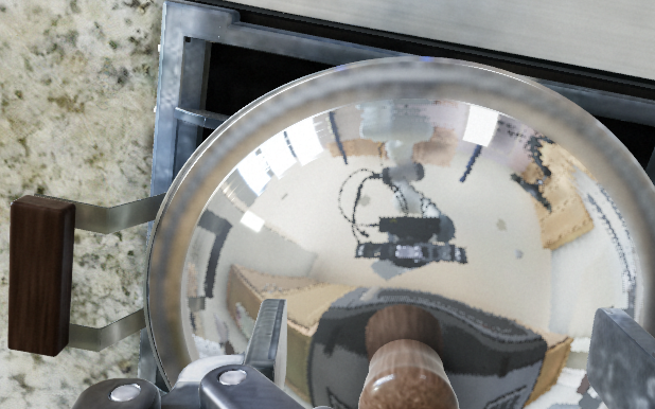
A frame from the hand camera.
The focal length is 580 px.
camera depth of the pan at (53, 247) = 263 mm.
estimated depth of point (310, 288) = 257 mm.
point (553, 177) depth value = 255 mm.
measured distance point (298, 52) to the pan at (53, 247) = 166 mm.
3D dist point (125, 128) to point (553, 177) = 268 mm.
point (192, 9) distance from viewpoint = 330 mm.
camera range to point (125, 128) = 384 mm.
